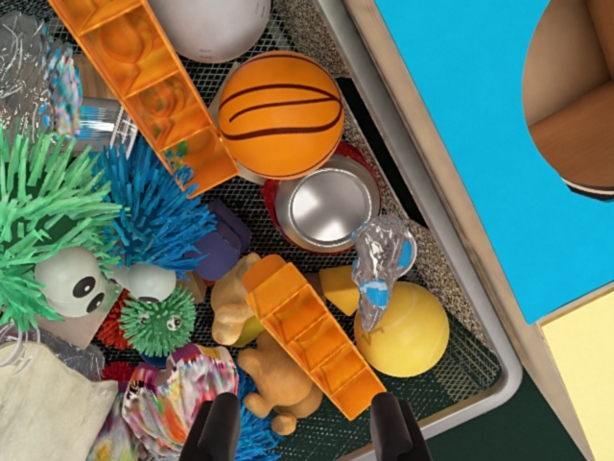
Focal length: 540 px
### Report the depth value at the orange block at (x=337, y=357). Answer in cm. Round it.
About 34 centimeters

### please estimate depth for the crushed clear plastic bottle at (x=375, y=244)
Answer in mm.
About 264 millimeters

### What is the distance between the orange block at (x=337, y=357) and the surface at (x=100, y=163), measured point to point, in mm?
About 181 millimeters

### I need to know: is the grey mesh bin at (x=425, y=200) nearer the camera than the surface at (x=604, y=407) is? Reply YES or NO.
NO

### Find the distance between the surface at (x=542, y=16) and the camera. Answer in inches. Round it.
About 11 inches

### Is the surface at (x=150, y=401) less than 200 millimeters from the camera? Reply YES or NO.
NO

